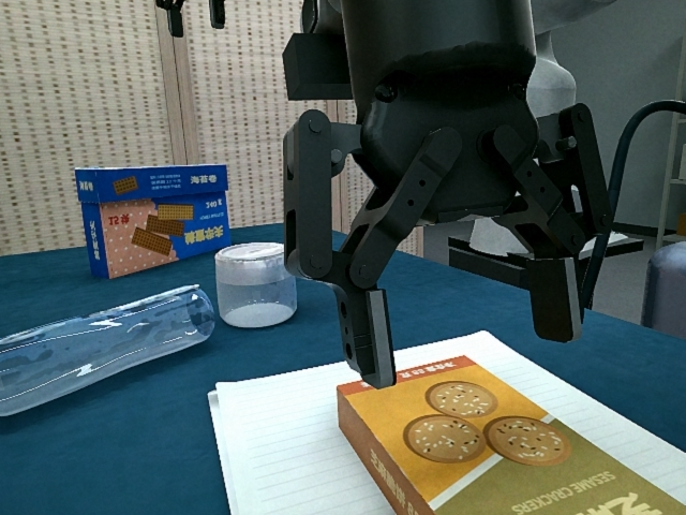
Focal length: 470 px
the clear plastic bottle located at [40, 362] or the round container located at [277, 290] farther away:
the round container
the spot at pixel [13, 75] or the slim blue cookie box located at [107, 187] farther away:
the spot at pixel [13, 75]
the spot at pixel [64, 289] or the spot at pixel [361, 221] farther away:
the spot at pixel [64, 289]
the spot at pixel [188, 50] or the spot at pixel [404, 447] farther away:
the spot at pixel [188, 50]
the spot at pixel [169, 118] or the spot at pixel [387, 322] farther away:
the spot at pixel [169, 118]
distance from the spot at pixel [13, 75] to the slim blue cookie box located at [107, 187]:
28.8 in
